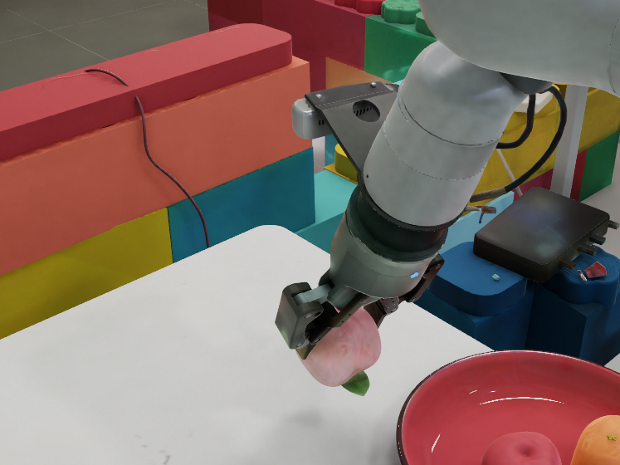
The spot at [305, 71] — depth, in feet? Reply in plain English. Estimated at 4.8 feet.
Give the range difference of the router @ [522, 240] relative to the spot at [390, 220]. Report lengths in feet. Reply in plain English. It's 2.7 feet farther away.
Compare the depth of the spot at [311, 303] and the spot at [64, 130]; which is closer to the camera? Reply in plain English. The spot at [311, 303], I think.
Camera-to-spot at [283, 213] range, in feet? Reply in plain English. I'd estimate 5.1 feet.
